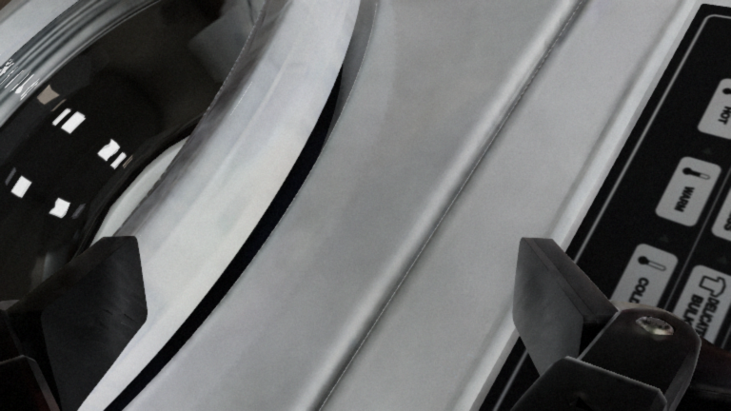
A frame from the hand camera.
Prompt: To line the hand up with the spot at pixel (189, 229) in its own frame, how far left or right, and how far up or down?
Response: left 61 millimeters / down 19 millimeters

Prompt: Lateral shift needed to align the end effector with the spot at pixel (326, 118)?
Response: left 13 millimeters

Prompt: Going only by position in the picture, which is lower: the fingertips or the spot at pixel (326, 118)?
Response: the fingertips

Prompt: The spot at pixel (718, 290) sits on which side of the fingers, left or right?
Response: right

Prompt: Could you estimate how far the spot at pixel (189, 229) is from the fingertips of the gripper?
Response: roughly 95 millimeters

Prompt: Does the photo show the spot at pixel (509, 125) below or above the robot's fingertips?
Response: above

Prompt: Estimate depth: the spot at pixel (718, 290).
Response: roughly 147 millimeters

